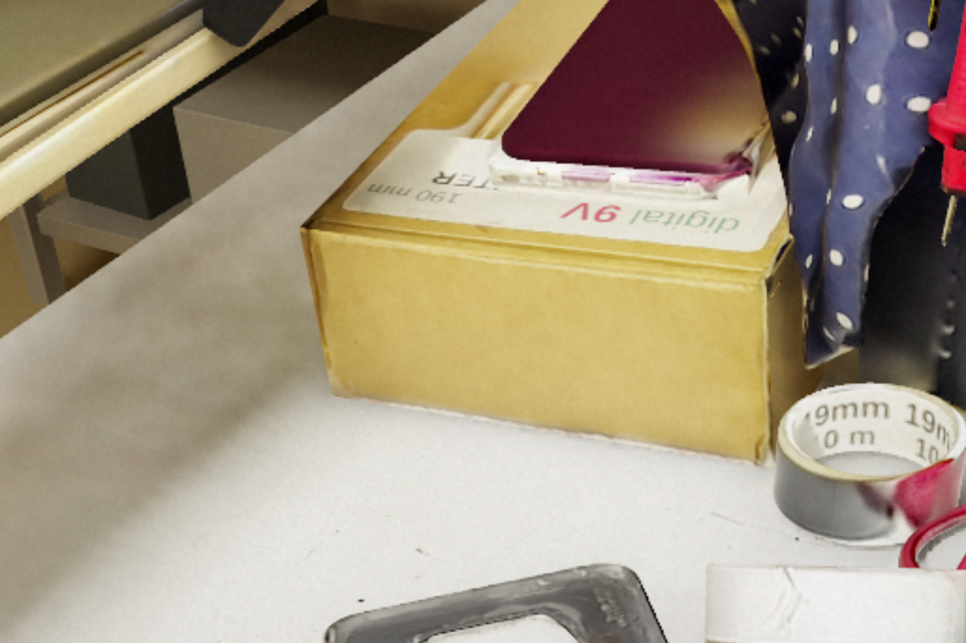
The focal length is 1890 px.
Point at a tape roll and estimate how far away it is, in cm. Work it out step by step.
Position in the image: (820, 427)
Opposite edges: (776, 455), (964, 473)
Span in the image = √((964 - 776)² + (473 - 455)²) = 189 px
True span ≈ 4.5 cm
Depth = focal length × true span / span in the image = 1890 × 4.5 / 189 = 45.0 cm
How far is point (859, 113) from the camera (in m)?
0.44
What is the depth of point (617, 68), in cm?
54.9
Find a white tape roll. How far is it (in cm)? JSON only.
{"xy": [859, 608], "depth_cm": 38.1}
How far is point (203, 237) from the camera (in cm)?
63.9
